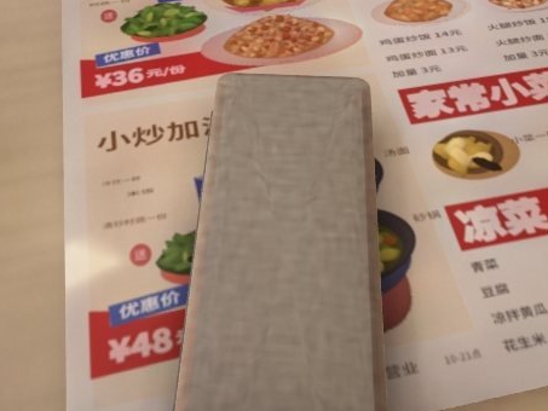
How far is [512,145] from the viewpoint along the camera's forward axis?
21.4 centimetres

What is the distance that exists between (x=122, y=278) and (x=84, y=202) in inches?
1.44

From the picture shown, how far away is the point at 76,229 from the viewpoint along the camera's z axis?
0.197 m

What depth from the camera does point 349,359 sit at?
14.4 cm

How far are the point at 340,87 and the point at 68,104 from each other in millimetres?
116

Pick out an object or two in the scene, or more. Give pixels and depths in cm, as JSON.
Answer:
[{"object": "grey glasses case", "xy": [271, 225], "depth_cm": 16.6}]

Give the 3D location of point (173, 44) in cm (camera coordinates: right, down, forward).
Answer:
(-4.6, -7.4, 24.5)

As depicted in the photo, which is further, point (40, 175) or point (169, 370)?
point (40, 175)

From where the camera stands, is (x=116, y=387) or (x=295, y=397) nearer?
(x=295, y=397)

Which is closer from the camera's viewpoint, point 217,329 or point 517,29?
point 217,329

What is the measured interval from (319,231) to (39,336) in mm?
101

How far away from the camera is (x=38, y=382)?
0.169 metres

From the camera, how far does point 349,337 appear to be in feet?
0.483

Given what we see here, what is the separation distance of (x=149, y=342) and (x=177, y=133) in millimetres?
88

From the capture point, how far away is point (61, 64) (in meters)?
0.240

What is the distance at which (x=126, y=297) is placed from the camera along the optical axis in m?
0.183

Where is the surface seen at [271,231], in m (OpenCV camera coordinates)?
(-0.001, 0.008, 0.165)

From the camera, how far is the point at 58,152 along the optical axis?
216 millimetres
